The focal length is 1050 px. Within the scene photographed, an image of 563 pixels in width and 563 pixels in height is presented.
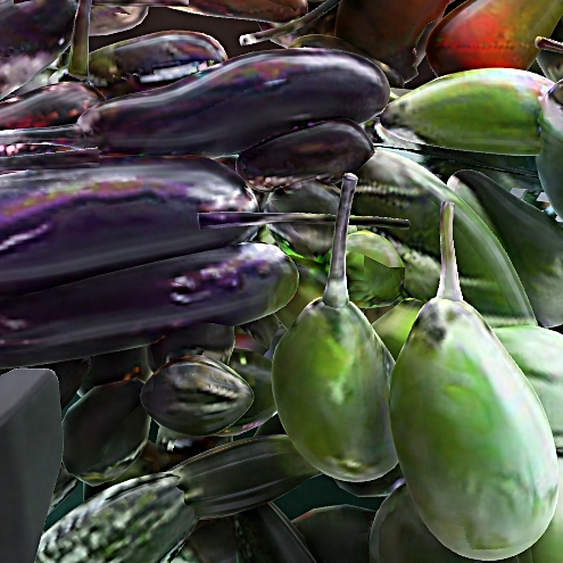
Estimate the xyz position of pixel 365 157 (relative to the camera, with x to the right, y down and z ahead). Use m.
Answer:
(0.034, -0.050, 0.420)

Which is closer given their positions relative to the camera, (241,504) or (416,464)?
(416,464)

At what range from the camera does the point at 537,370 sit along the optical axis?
0.390m

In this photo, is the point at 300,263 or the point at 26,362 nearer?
the point at 26,362

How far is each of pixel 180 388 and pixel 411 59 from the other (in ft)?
0.671

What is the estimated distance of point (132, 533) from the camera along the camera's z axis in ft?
1.197

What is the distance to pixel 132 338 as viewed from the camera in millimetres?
383

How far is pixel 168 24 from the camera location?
1.766ft

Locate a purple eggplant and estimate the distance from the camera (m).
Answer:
(159, 116), 0.386 m

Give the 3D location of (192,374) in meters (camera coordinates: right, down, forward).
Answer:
(-0.031, 0.033, 0.375)

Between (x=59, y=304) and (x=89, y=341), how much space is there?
1.8cm

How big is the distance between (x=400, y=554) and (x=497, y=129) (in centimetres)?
17.7

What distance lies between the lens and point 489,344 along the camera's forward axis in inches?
14.16

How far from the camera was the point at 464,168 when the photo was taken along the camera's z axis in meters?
0.467

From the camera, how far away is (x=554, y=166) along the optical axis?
43.9 centimetres

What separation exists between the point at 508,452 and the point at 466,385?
2.6cm

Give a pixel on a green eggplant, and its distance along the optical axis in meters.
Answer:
(482,396), 0.351 meters

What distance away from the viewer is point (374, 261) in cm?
40.3
